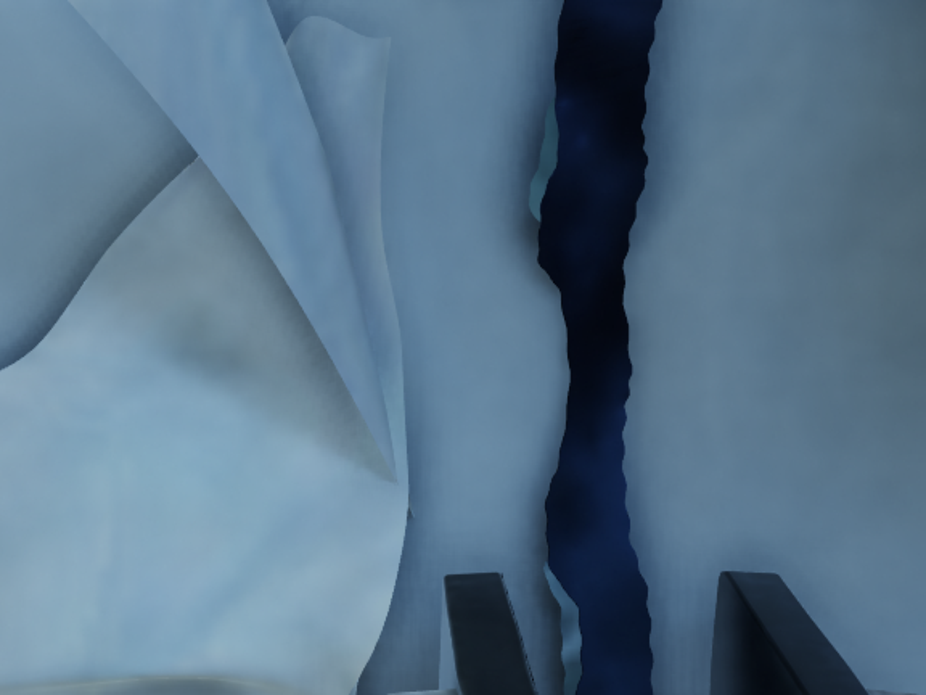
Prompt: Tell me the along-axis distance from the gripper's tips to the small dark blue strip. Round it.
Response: 1cm.

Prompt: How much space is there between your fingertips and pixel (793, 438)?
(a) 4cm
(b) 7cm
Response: a

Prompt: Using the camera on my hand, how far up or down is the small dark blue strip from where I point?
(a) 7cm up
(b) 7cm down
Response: a

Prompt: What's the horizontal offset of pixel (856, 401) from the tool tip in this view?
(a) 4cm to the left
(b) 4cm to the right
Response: b

